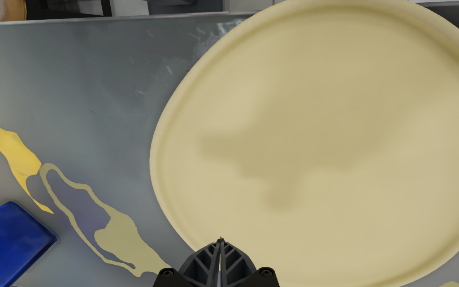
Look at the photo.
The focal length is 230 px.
fingertip move to point [156, 140] ... left 7.1 cm, then up 5.8 cm, then forward 8.5 cm
Euclidean distance to point [5, 210] from fingertips ... 34.8 cm
wrist-cam vertical offset from the gripper axis to point [205, 63] ... up 12.8 cm
lateral correction for point [205, 63] ... left 1.5 cm
forward distance from fingertips along the gripper's axis to point [205, 63] ... 5.2 cm
